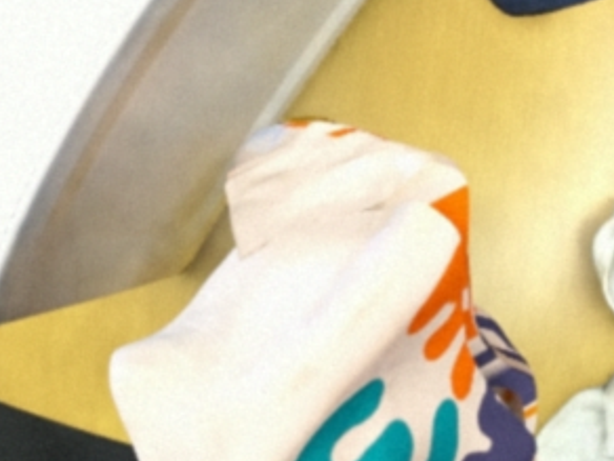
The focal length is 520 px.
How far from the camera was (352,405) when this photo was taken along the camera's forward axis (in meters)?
0.119

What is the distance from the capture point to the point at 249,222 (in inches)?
6.77

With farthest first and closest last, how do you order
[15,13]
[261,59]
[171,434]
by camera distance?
1. [261,59]
2. [15,13]
3. [171,434]

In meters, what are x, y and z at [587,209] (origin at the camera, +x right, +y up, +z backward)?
(0.242, 0.021, -0.403)

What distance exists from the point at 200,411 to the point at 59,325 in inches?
16.26

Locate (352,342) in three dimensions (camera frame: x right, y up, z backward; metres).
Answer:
(0.010, -0.024, -0.112)

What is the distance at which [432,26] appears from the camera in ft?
1.388

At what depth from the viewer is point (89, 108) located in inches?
7.05

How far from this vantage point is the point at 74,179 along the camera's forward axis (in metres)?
0.204

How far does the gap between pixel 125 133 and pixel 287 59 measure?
178mm

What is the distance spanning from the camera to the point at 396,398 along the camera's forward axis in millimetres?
128

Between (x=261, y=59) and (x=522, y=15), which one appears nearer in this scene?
(x=261, y=59)

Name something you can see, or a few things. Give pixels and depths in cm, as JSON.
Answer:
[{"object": "cream cloth", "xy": [310, 314], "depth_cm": 12.1}]

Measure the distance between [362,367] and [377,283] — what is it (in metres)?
0.019

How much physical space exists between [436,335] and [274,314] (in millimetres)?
45

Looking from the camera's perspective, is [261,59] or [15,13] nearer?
[15,13]

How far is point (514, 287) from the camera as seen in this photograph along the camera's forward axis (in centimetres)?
41.1

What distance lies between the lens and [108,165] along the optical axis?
0.232 metres
